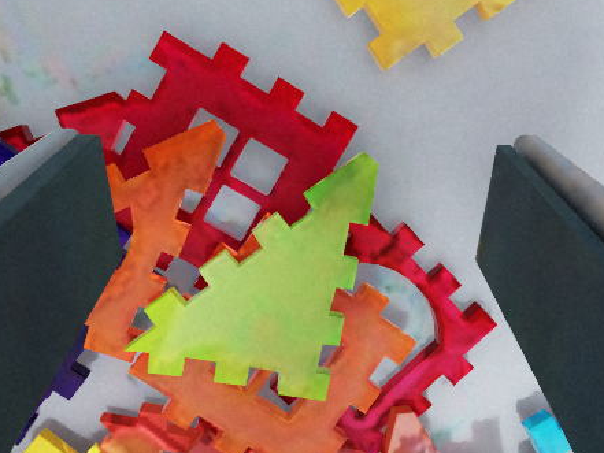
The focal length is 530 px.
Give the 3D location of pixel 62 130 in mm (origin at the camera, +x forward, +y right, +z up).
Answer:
(76, -34, 14)

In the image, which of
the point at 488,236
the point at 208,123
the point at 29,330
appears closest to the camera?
the point at 29,330

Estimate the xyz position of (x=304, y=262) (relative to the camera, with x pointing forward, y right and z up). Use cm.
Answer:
(11.5, 0.1, -0.8)

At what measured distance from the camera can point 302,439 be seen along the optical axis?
0.405ft

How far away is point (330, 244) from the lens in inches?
4.52

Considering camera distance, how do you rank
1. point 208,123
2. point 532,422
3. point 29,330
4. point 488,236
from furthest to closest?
point 532,422 > point 208,123 > point 488,236 > point 29,330

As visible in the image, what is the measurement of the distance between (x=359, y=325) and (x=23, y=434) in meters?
0.083

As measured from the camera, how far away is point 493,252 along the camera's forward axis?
0.256 ft

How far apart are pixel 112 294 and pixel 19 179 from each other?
5.6 centimetres

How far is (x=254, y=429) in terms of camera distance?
12.2 centimetres

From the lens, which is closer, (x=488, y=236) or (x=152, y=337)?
(x=488, y=236)

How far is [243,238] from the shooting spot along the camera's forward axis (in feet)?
0.397

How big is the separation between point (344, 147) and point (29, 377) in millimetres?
80

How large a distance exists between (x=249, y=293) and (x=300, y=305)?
1.1 cm

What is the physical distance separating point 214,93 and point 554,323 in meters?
0.083

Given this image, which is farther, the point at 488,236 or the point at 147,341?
the point at 147,341

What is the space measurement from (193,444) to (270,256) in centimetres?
5.1

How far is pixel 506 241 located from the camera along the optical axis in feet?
0.240

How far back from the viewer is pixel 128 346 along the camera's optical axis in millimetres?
113

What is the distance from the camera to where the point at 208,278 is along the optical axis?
0.370ft

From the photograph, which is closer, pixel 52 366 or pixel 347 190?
pixel 52 366

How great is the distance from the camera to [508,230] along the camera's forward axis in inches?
2.84

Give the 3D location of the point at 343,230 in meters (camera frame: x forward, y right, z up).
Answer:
(0.115, 0.009, -0.001)
